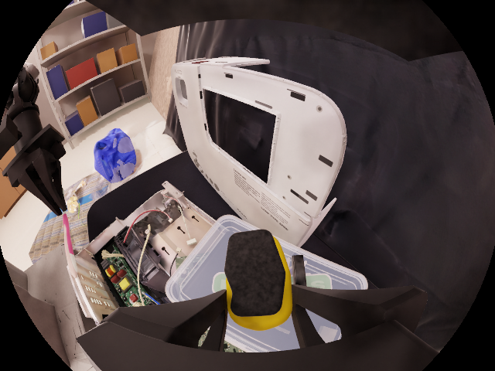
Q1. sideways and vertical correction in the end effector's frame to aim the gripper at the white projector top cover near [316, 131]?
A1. right 3.9 cm; up 10.5 cm

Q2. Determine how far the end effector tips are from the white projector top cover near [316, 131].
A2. 11.3 cm

